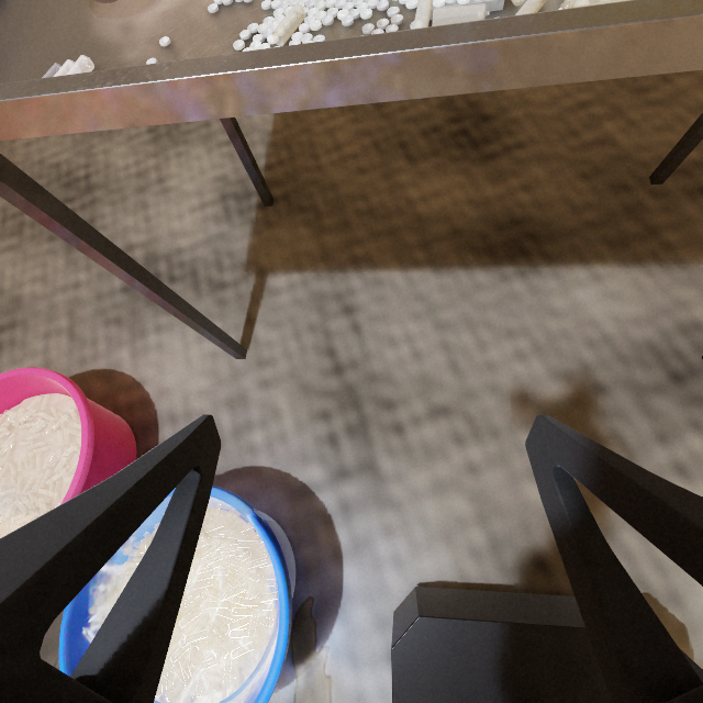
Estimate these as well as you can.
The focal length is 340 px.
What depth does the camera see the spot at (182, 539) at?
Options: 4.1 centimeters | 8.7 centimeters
8.7 centimeters
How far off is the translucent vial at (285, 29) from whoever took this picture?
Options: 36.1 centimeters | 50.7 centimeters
36.1 centimeters
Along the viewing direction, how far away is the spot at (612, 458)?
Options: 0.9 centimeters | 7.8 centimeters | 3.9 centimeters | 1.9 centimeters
7.8 centimeters
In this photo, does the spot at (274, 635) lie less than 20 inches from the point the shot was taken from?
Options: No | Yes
No
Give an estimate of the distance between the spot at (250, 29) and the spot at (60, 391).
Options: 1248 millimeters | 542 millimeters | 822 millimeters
1248 millimeters
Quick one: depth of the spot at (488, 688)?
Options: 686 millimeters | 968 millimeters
686 millimeters
